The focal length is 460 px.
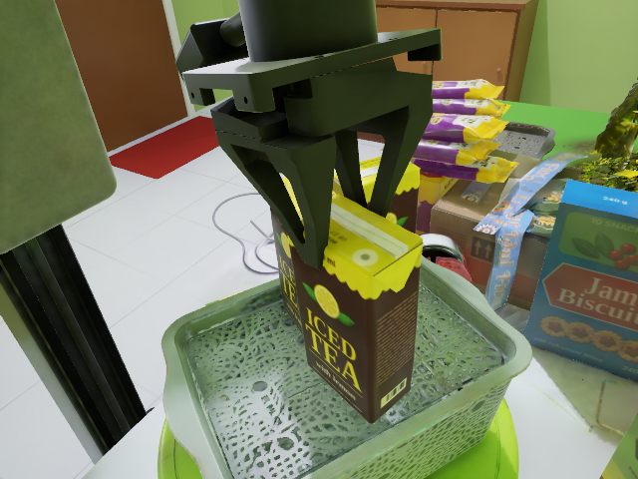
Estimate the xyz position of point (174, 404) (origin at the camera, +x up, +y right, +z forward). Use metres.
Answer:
(-0.114, -0.099, 0.316)

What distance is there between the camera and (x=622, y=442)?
0.341 meters

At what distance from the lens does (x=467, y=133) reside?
610 mm

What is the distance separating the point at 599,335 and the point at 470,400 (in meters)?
0.293

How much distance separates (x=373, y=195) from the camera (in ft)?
0.784

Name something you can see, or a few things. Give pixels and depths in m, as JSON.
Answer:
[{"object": "blue banner strip", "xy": [512, 225], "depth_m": 0.578}, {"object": "tea carton", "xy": [367, 341], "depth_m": 0.231}, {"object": "wrapped cake", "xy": [479, 149], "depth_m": 0.620}, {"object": "perforated plastic container", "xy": [443, 290], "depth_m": 0.404}]

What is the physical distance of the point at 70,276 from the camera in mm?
671

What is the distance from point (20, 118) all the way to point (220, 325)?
28.6 cm

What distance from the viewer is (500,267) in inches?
22.42

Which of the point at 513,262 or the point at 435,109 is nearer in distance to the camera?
the point at 513,262

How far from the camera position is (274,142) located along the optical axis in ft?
0.606

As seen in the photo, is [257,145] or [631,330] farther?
[631,330]

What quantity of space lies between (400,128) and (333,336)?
12.0cm

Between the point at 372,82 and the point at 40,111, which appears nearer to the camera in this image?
the point at 372,82

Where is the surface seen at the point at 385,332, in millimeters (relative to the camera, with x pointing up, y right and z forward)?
(-47, 34, 233)

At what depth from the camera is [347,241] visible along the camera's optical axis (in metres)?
0.224

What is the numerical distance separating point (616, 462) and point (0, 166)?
594mm

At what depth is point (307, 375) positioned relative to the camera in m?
0.345
